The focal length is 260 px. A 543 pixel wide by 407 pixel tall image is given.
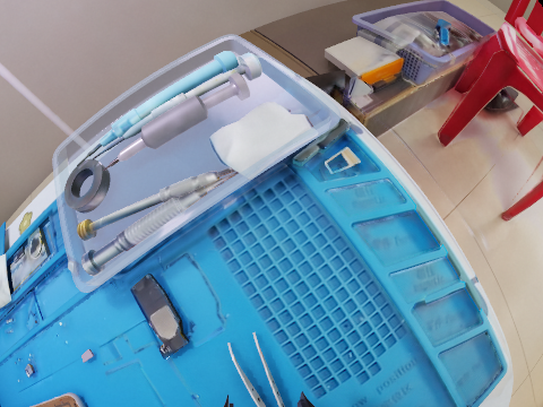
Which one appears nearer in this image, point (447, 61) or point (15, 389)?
point (15, 389)

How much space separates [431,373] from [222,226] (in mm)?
159

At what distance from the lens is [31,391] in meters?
0.103

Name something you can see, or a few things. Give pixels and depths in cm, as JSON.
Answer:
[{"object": "black speaker module", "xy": [146, 297], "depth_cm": 13.0}, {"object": "white box", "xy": [358, 63], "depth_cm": 47.7}, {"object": "red plastic chair", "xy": [480, 84], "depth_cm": 41.3}, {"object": "purple basket", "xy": [434, 50], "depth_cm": 44.5}, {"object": "silver tweezers", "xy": [260, 405], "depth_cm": 10.2}]

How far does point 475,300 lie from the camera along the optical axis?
12.3 centimetres

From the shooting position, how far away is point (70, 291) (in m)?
0.138

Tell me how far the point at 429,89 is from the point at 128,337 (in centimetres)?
82.8

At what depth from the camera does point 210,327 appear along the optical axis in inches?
5.04

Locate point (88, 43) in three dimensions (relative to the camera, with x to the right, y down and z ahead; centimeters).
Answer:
(-51.4, -49.1, 51.1)

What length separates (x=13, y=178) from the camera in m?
0.611

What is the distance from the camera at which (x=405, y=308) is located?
12.2 cm

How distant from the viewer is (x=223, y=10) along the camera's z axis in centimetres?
70.0

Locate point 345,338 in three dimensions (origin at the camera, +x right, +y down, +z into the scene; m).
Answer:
(0.042, 0.072, 0.122)

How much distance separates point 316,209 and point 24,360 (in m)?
0.276

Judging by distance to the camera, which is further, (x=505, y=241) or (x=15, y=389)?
(x=505, y=241)

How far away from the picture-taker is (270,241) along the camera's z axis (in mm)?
144

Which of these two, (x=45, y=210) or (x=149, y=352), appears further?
(x=45, y=210)

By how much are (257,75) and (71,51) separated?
2.448 ft
